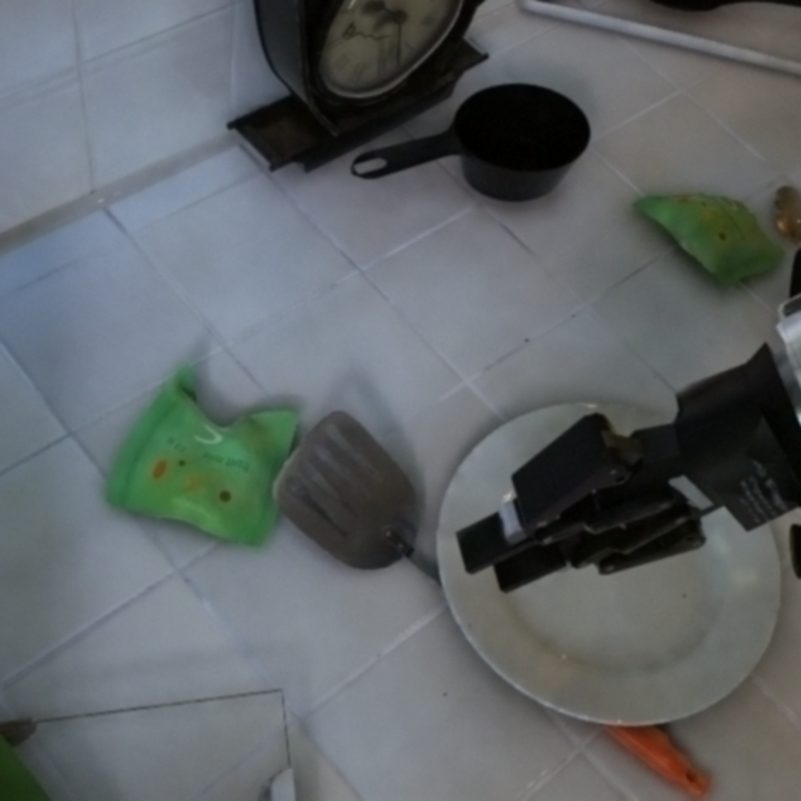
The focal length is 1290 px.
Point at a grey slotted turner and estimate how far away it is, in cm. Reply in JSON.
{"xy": [390, 513], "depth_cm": 77.0}
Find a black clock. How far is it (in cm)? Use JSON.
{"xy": [348, 36], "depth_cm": 84.4}
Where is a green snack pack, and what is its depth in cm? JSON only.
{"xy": [174, 448], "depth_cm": 75.1}
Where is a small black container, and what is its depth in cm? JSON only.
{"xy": [512, 165], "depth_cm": 97.0}
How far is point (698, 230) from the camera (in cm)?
93.5
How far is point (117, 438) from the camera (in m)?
0.78
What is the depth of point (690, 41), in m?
1.08
